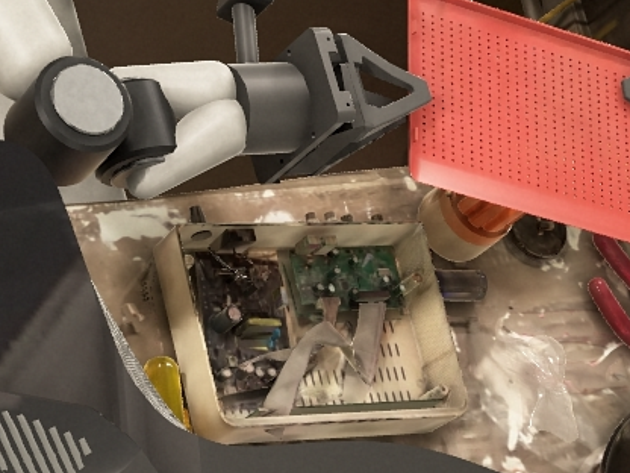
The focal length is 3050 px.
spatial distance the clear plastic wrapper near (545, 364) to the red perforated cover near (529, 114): 0.9ft.
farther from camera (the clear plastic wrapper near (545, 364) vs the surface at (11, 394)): The clear plastic wrapper near (545, 364).
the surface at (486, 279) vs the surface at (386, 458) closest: The surface at (386, 458).
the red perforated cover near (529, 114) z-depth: 6.6ft.
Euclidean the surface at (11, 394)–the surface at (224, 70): 1.4ft.
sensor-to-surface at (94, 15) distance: 10.5ft.
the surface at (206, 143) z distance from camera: 6.1ft.
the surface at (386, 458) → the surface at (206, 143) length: 1.3ft.
